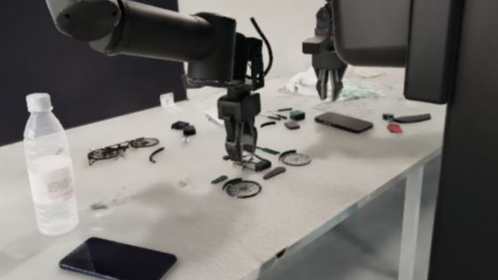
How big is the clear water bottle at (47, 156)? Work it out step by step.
Real size ≈ 20.5 cm
Edge pixels: (39, 111), (61, 233)
Size in pixels = sqrt((61 - 39)^2 + (233 - 111)^2) = 124 px
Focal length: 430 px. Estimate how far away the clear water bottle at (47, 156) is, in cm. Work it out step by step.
Depth = focal length * real size / size in pixels = 430 * 20.5 / 124 = 71.1 cm
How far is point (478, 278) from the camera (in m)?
0.598
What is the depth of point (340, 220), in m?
0.738
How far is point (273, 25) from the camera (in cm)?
167.0
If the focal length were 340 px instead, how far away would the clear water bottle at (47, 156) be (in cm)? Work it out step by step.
Depth = focal length * real size / size in pixels = 340 * 20.5 / 124 = 56.2 cm
